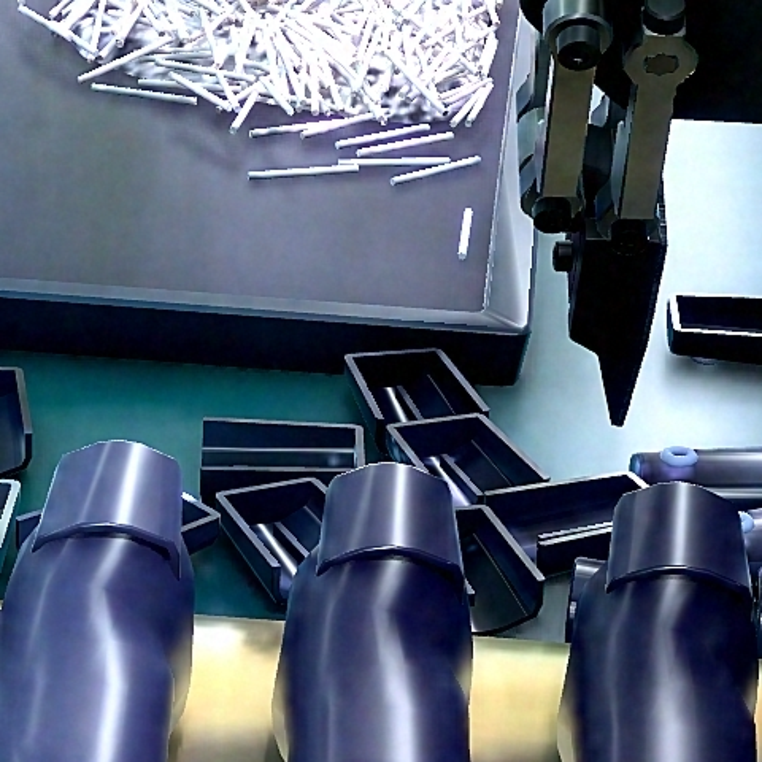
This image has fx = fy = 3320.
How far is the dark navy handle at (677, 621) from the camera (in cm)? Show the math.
Actual span ≈ 2.6 cm
Opposite edges: (573, 621), (754, 621)
Apparent span = 754 - 573 = 181 px
Depth = focal length × actual span / apparent span = 3320 × 2.6 / 181 = 47.7 cm
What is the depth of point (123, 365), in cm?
62.4
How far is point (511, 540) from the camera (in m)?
0.547
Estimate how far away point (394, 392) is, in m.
0.614
